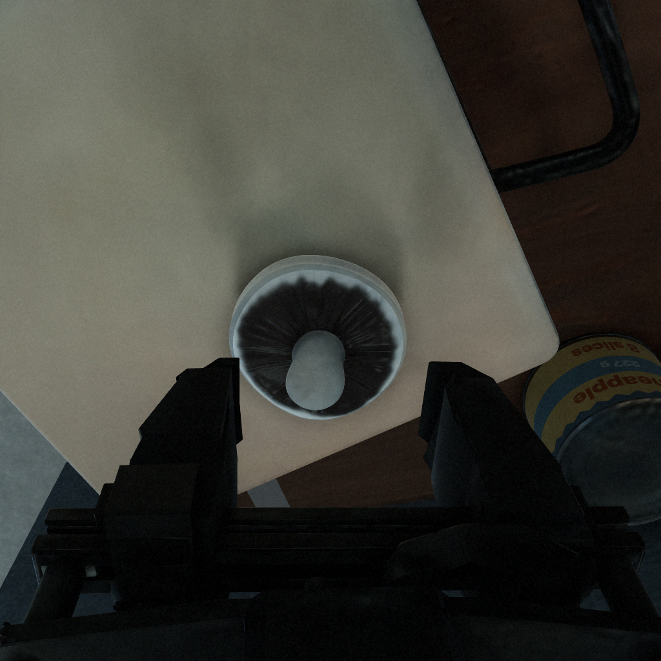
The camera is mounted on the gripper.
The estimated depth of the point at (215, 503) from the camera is 4.4 inches.
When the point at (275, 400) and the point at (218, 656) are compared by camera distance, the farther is the point at (275, 400).
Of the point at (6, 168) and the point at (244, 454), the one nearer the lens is the point at (6, 168).
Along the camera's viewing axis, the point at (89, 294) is 7.5 inches out.
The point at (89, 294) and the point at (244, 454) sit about 2.6 inches from each other.
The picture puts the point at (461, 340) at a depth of 7.7 inches.
